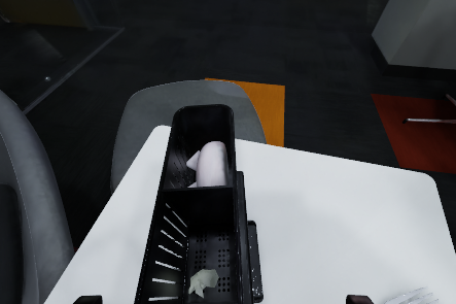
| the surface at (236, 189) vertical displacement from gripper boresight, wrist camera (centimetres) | up by 1.8 |
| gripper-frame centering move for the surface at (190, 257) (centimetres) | left by 4.5 and down by 7.3 |
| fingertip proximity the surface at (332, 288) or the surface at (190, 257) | surface at (190, 257) |
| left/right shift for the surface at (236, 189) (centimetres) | right by 0.3 |
